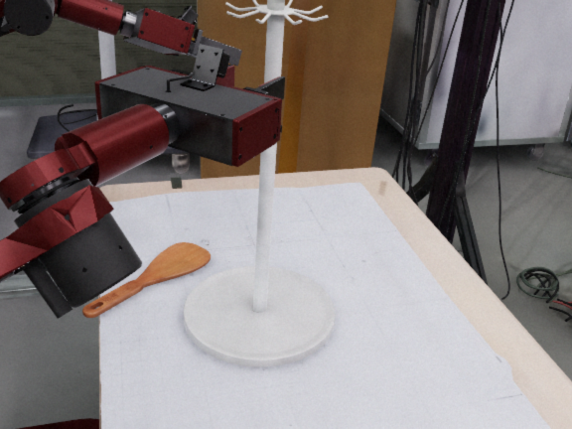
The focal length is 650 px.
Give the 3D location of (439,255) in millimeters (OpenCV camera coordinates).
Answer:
(261, 70, 1097)

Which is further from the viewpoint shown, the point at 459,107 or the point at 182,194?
the point at 459,107

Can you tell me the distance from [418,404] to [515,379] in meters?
0.16

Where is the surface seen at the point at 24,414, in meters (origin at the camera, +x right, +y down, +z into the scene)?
(-0.629, 0.481, 1.574)

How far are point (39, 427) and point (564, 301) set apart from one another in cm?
160.4

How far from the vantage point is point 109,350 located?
2.718ft

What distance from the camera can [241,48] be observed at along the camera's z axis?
260.3 cm

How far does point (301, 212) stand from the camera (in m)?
1.17

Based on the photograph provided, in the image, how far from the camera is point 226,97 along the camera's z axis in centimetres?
59.0

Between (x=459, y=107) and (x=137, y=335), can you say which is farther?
(x=459, y=107)

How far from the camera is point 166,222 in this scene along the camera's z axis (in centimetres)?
111.0

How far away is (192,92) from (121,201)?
2.032 feet

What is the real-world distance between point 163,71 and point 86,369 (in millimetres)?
1266

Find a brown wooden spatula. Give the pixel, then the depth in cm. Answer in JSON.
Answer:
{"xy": [183, 264], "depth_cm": 99.1}

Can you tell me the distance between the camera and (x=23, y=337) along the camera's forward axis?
1.82 m

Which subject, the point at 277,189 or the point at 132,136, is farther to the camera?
the point at 277,189

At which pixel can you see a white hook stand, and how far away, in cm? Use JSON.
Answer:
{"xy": [239, 315], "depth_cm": 88.2}

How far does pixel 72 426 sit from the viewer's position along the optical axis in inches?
43.71

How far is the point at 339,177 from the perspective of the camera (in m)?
1.34
